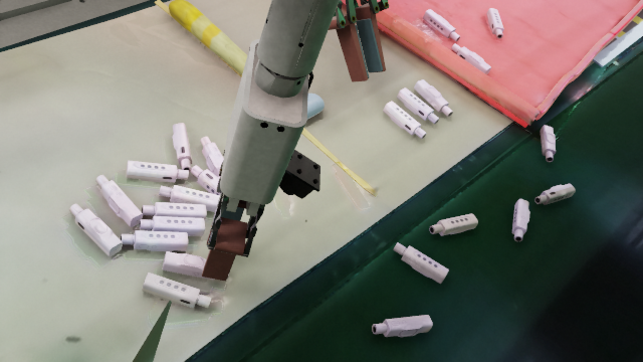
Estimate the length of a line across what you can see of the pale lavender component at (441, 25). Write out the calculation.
Actual size ≈ 5.9 cm
Edge pixels: (425, 12), (459, 39)
Size in the image = √((459 - 425)² + (39 - 12)²) = 43 px
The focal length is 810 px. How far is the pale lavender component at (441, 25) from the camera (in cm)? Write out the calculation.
Depth = focal length × actual size / size in the image = 810 × 5.9 / 43 = 111.1 cm
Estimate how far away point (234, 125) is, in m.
0.561
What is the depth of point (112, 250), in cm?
67.6
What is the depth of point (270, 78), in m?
0.535
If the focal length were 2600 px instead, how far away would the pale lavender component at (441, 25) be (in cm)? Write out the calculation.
Depth = focal length × actual size / size in the image = 2600 × 5.9 / 43 = 356.7 cm
